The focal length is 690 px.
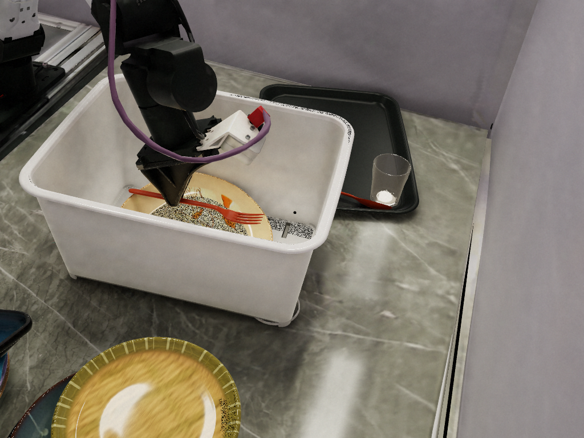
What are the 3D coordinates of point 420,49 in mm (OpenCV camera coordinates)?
(228, -300, 1228)

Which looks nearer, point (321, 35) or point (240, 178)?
point (240, 178)

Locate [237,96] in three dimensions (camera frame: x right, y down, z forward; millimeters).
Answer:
(-73, -165, 933)

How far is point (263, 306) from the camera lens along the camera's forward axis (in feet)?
2.713

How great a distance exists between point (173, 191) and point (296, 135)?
0.182 metres

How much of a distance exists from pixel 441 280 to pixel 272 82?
553 millimetres

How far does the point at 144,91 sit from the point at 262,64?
1.920ft

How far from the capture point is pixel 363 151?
45.62 inches

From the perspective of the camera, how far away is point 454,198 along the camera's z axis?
109.0 cm

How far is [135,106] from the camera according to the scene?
963 millimetres

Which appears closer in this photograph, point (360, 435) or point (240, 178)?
point (360, 435)

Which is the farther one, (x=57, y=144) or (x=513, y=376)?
(x=57, y=144)

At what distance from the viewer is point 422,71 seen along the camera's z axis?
4.113ft

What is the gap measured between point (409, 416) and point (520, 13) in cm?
70.6

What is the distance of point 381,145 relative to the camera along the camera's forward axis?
3.866 feet

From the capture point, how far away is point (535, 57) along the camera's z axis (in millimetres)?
955

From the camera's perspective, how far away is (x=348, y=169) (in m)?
1.116

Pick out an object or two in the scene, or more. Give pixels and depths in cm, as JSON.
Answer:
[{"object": "clear drinking glass", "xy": [385, 167], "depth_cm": 105.6}]
